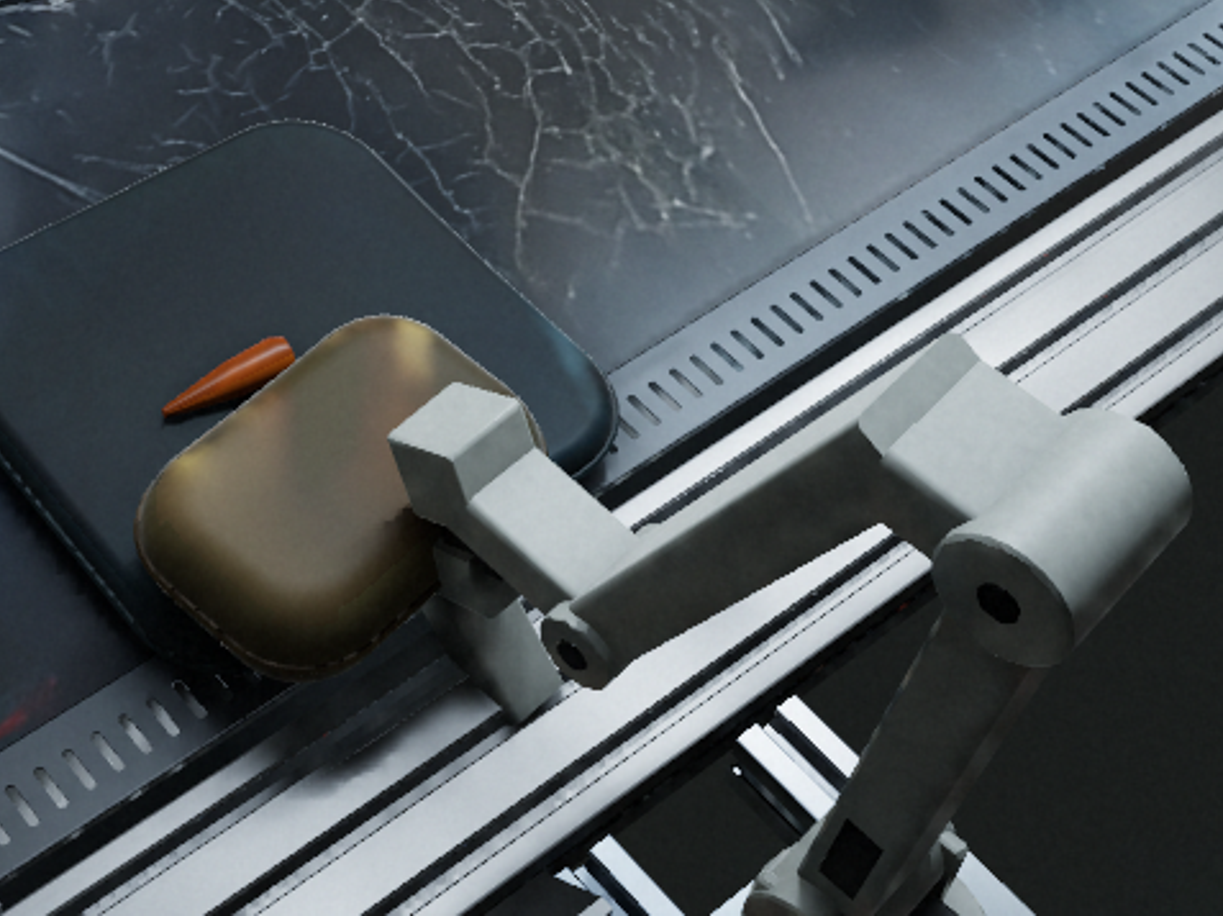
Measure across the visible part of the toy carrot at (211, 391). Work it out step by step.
Real span ≈ 5.1 cm
Edge pixels: (164, 418), (289, 348)
Apparent span = √((289 - 164)² + (418 - 348)²) = 143 px
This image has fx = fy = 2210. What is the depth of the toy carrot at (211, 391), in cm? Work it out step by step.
Distance = focal length · real span / apparent span = 2210 · 5.1 / 143 = 78.8 cm
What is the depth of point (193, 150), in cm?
92.2
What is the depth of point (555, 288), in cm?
88.1
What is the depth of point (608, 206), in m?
0.91
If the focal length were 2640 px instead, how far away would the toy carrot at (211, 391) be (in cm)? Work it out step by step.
Distance = focal length · real span / apparent span = 2640 · 5.1 / 143 = 94.2 cm
